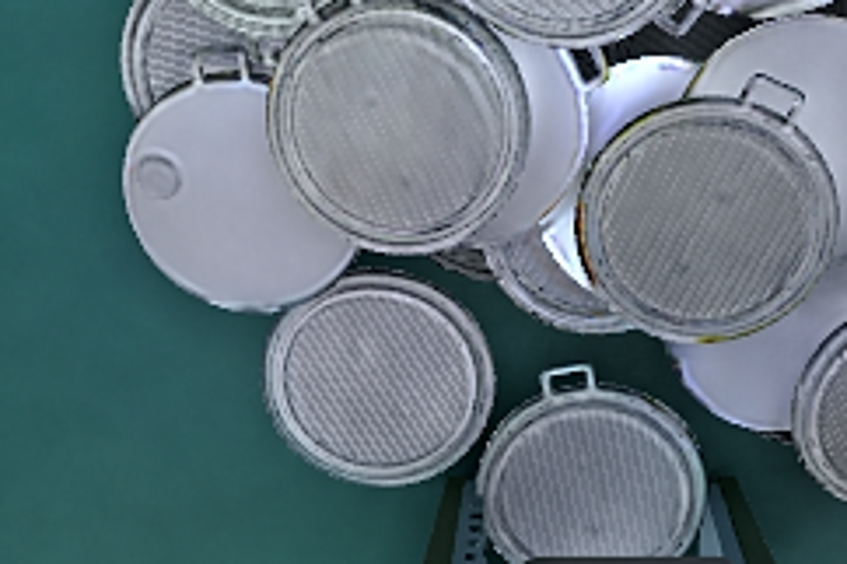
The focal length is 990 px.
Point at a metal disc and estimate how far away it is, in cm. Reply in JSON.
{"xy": [586, 467], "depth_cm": 17.9}
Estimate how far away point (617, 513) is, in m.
0.181
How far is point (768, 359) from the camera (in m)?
0.175
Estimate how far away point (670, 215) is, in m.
0.158
